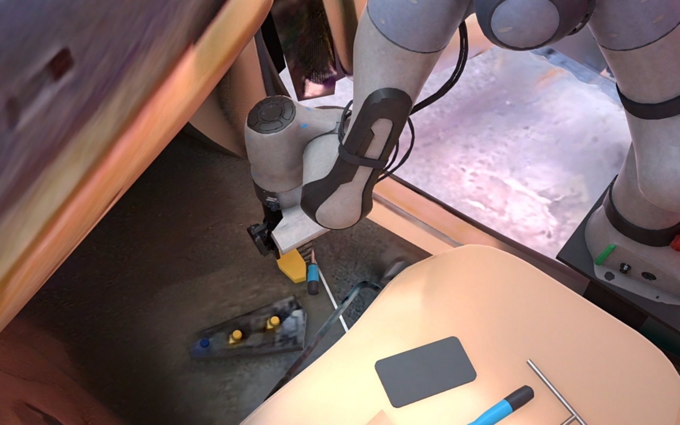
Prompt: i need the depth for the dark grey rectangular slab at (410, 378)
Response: Approx. 39.3 inches.

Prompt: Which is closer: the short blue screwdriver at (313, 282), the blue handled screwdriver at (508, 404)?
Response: The blue handled screwdriver.

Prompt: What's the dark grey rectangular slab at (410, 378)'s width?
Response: Approx. 2.6 inches.

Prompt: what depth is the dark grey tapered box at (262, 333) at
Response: Approx. 51.2 inches.

